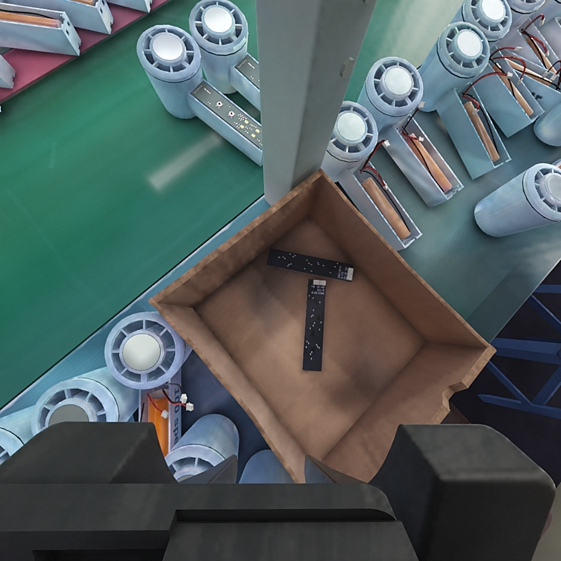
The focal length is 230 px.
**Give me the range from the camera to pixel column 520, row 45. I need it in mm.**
approximately 275 millimetres

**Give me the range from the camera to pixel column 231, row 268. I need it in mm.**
approximately 219 millimetres

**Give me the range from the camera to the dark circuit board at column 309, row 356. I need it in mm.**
approximately 230 millimetres

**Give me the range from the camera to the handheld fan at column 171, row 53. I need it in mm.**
approximately 218 millimetres

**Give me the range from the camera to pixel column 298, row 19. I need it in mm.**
approximately 88 millimetres

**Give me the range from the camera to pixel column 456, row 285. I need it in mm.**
approximately 255 millimetres

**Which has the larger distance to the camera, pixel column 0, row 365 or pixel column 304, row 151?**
pixel column 0, row 365

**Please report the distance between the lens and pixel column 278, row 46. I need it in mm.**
approximately 103 millimetres

